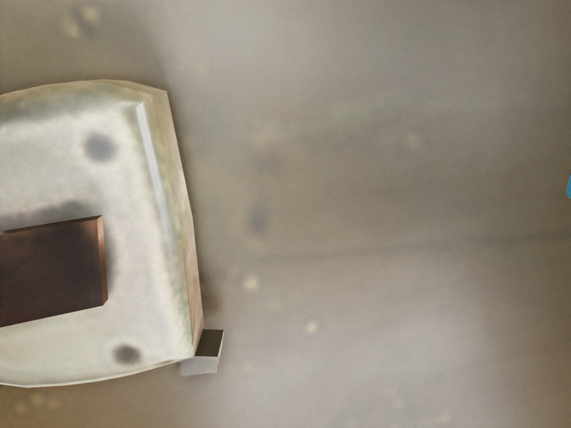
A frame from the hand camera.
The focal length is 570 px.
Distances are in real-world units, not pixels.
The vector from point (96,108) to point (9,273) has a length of 1.5 inches.
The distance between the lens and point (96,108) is 4.5 inches.
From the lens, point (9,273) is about 4.5 inches away.
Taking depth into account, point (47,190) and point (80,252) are 0.6 inches apart.
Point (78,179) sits 4.6 inches from the camera.
